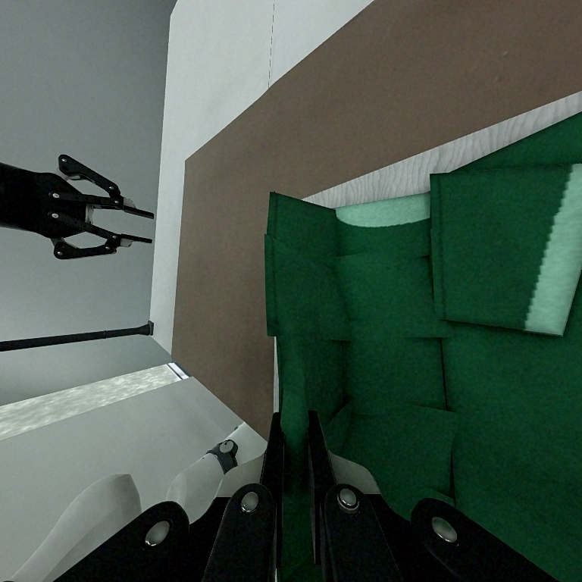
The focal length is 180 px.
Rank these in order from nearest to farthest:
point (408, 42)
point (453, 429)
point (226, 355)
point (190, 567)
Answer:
point (190, 567) < point (453, 429) < point (408, 42) < point (226, 355)

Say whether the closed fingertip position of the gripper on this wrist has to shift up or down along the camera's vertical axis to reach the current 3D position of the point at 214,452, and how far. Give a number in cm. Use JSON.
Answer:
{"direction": "down", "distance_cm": 34.7}

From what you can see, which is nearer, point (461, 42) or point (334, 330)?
point (334, 330)

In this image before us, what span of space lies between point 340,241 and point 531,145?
133mm

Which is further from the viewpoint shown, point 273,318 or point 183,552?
point 273,318

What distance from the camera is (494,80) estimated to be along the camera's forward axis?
194 mm

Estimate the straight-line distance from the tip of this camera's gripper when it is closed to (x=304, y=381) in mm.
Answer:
24

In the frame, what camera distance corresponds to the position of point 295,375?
9.0cm

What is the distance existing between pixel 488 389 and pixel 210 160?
2.547 feet

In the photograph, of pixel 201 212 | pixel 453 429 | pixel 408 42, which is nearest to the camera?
pixel 453 429

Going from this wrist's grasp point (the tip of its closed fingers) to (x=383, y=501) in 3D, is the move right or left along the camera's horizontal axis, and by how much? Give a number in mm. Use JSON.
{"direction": "right", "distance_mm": 23}

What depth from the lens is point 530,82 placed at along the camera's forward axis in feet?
0.588

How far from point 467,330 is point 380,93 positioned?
1.150 ft

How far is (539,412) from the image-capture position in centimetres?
11.0

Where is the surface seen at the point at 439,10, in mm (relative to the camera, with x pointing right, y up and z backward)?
(187, 355, -225)

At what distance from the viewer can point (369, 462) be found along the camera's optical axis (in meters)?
0.157

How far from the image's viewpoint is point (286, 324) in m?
0.111

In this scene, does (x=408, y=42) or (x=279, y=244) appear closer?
(x=279, y=244)

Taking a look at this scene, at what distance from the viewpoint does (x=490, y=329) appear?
0.404 ft

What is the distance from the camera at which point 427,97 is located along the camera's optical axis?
0.755ft

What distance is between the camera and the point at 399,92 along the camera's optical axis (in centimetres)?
25.0

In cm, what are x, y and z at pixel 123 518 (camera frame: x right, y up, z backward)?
(-29.8, -40.4, -31.6)

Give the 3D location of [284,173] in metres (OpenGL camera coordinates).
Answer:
(-0.014, 0.248, -0.378)

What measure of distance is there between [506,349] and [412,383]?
0.207ft

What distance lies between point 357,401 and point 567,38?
1.269 feet

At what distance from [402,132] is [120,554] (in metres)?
0.391

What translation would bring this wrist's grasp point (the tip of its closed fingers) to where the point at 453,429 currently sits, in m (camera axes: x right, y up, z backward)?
(0.118, -0.034, -0.046)
